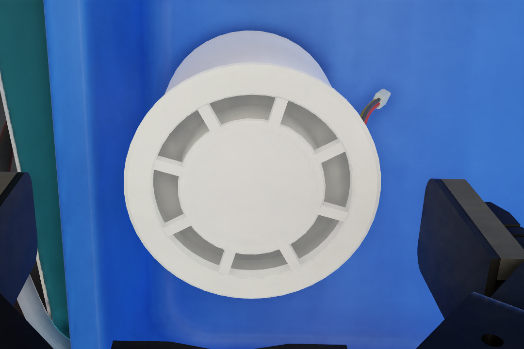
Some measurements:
The separation between the fingertips and the surface at (x=356, y=277) measures 0.086 m.
In the wrist camera view, aligning the jaws with the surface at (x=241, y=343) takes a move of 0.006 m to the right and 0.078 m down.
The three-part move needed to put the fingertips on the surface at (x=122, y=319) is 0.032 m to the left, 0.057 m down and 0.038 m forward.
In camera coordinates, the surface at (x=241, y=343) has a depth of 0.234 m.
